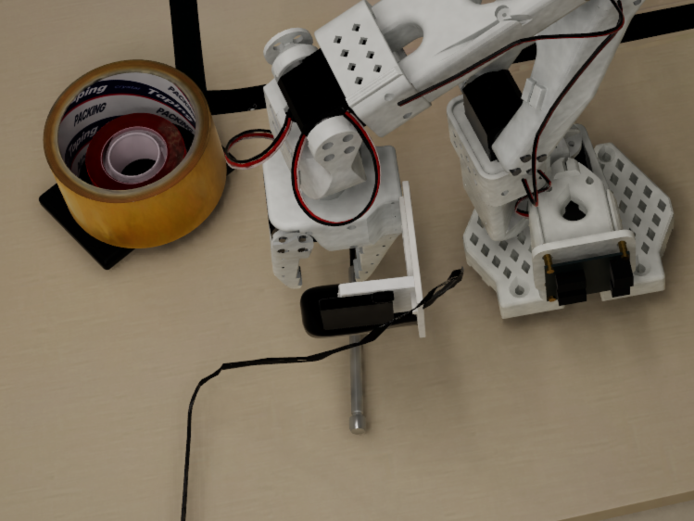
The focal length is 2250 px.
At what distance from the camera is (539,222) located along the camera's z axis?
3.670 ft

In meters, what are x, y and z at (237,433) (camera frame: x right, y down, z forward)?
(-0.057, 0.090, 1.168)

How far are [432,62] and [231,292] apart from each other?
25.6 cm

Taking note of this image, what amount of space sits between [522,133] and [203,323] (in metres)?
0.233

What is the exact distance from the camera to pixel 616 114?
4.065ft

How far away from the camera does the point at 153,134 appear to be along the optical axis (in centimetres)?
122.8

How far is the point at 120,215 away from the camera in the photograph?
1190mm

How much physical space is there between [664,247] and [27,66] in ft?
1.267

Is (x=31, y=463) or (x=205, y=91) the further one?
(x=205, y=91)

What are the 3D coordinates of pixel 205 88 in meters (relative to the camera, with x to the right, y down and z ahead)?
(-0.081, -0.098, 1.277)

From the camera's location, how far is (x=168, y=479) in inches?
45.65

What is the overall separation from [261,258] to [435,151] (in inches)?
4.47

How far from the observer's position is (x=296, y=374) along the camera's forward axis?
1181mm

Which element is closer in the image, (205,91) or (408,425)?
(408,425)

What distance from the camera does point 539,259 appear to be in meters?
1.101

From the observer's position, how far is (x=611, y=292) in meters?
1.116

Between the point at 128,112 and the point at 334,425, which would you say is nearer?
the point at 334,425
